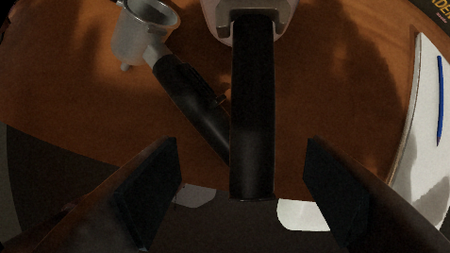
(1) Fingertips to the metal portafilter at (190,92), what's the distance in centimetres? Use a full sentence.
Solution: The metal portafilter is located 8.1 cm from the end effector's fingertips.
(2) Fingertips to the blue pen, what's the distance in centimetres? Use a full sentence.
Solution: The blue pen is located 29.8 cm from the end effector's fingertips.
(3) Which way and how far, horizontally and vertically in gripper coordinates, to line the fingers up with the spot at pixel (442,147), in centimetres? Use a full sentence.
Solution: It's 31.3 cm to the right and 2.8 cm down in the gripper's frame.
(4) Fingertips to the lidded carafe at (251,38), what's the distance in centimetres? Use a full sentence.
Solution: The lidded carafe at (251,38) is located 6.2 cm from the end effector's fingertips.
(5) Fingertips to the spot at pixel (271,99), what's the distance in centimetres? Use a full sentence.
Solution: The spot at pixel (271,99) is located 3.5 cm from the end effector's fingertips.
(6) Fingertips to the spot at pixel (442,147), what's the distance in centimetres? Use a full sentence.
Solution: The spot at pixel (442,147) is located 32.3 cm from the end effector's fingertips.
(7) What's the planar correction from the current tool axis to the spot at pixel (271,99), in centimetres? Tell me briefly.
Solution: Shift 1.5 cm to the right and 2.3 cm up.
